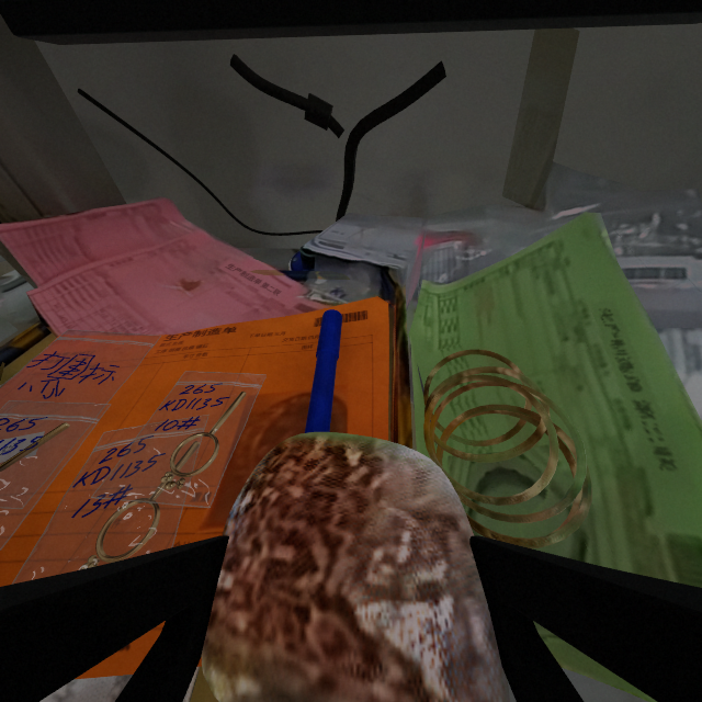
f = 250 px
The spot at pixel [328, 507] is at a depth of 6.8 centimetres.
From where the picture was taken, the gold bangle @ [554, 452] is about 10.9 centimetres away.
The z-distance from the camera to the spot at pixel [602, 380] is 12.8 centimetres.
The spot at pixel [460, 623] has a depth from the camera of 5.5 centimetres.
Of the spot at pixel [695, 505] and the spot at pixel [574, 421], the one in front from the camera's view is the spot at pixel [695, 505].
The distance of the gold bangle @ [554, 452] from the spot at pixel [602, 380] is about 5.3 centimetres.
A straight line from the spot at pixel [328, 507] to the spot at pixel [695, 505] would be 13.4 centimetres long.
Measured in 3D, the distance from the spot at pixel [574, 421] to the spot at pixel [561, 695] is 11.8 centimetres.
